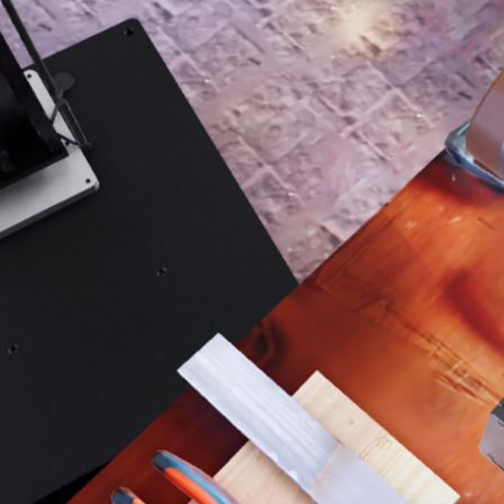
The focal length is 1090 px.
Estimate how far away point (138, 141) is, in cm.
138.0
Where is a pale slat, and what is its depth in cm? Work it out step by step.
Position in the image: (352, 482)
Edge pixels: (283, 472), (325, 427)
Size in the image = √((325 − 283)² + (472 − 427)²) = 62 px
True size ≈ 4.4 cm
Distance from the camera = focal length × true size / size in the image = 1090 × 4.4 / 62 = 77.4 cm
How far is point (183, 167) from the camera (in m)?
1.371
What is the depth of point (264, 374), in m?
0.801
